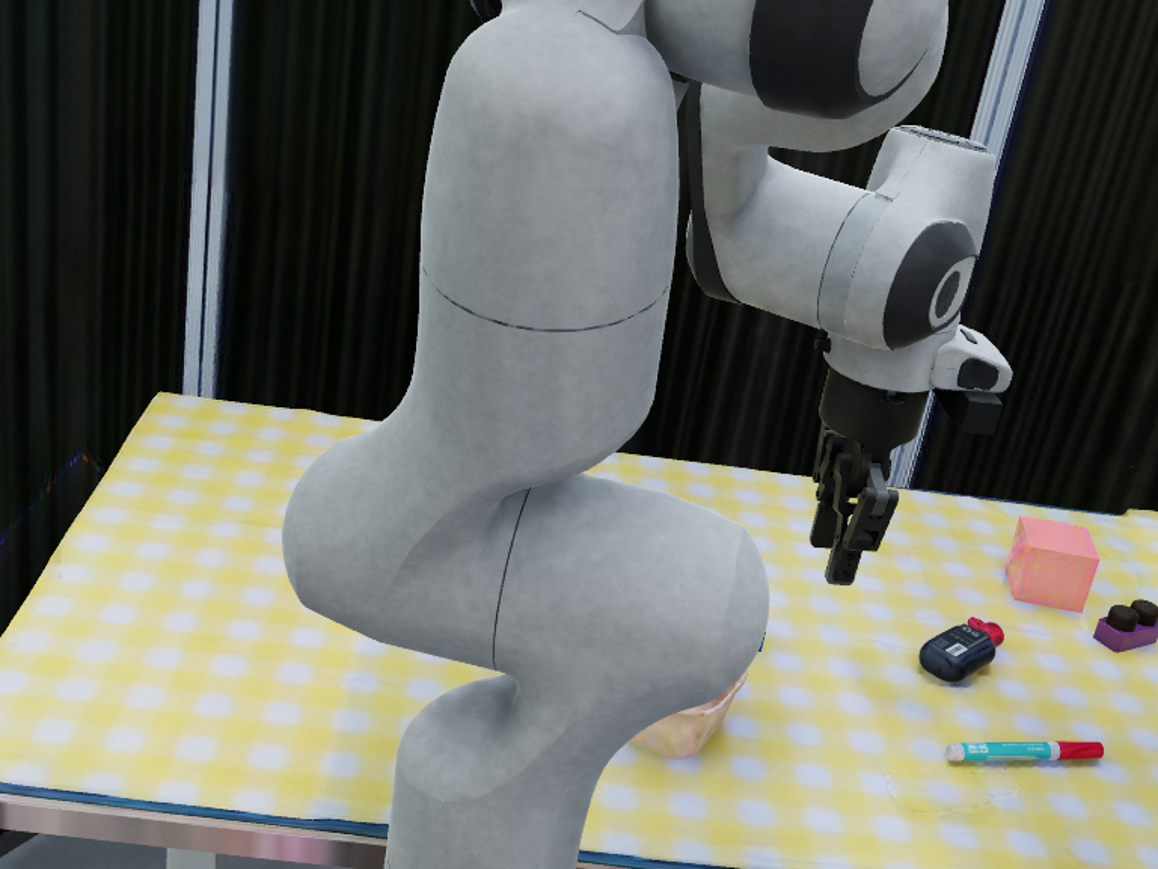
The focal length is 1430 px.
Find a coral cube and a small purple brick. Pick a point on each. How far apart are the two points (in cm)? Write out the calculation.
Coral cube: pixel (1066, 581), depth ≈ 146.9 cm
Small purple brick: pixel (1128, 629), depth ≈ 141.4 cm
Difference across the image ≈ 5.9 cm
Depth difference = 146.9 − 141.4 = 5.5 cm
Total distance = √(difference across the image² + depth difference²) = √(5.9² + 5.5²) = 8.1 cm
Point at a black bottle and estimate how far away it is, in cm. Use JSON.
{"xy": [952, 660], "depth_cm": 131.6}
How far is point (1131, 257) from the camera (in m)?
1.829
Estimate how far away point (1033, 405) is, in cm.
194.7
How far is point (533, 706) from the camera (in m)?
0.726
